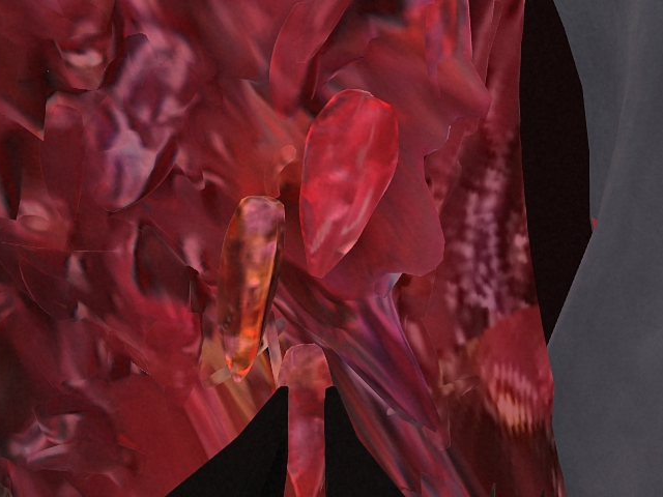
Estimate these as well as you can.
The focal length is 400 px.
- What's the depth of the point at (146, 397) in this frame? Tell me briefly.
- Around 8.8 inches.
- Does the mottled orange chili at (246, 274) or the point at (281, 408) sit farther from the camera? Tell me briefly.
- That's the mottled orange chili at (246, 274).
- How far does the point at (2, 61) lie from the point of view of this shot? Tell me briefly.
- It's roughly 5.1 inches from the lens.
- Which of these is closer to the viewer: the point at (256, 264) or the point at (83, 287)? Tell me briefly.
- It looks like the point at (256, 264) is nearer.
